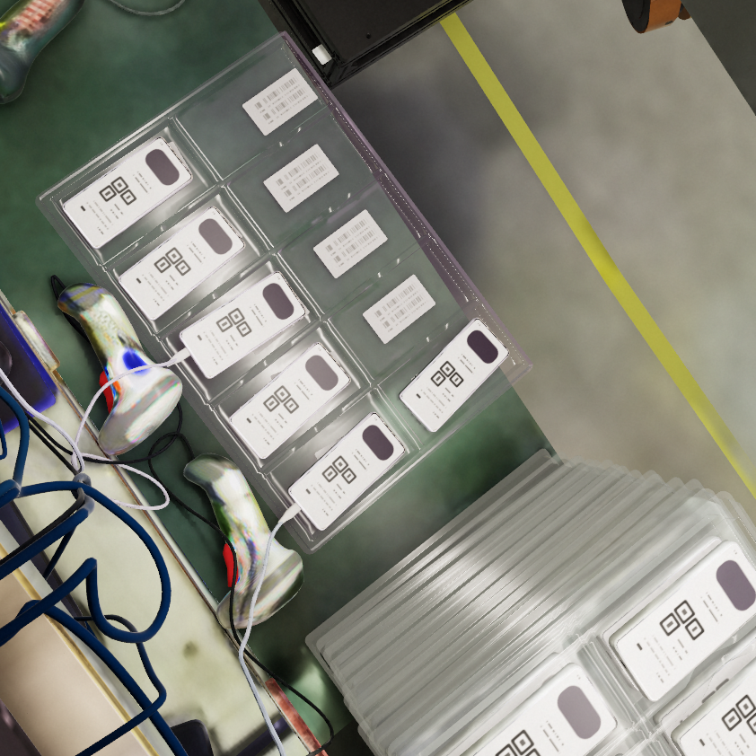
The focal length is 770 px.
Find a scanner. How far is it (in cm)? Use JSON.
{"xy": [135, 394], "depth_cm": 80.2}
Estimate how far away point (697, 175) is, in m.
1.856
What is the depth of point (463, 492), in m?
0.926
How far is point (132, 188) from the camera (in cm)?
86.9
